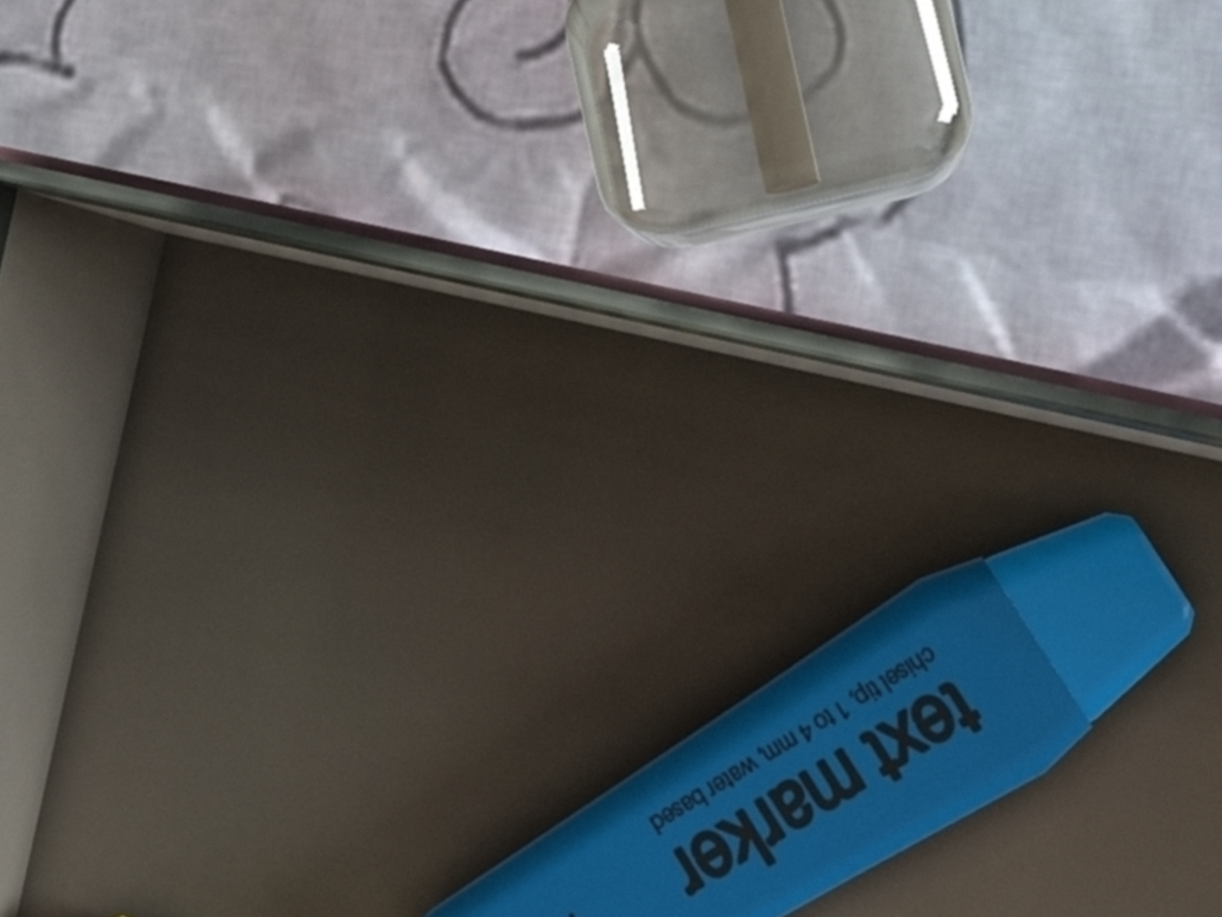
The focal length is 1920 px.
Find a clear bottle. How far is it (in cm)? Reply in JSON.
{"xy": [680, 76], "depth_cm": 21.6}
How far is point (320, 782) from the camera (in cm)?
24.6
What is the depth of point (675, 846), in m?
0.227
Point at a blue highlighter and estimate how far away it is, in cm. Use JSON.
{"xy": [982, 722], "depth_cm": 22.2}
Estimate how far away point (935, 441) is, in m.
0.236
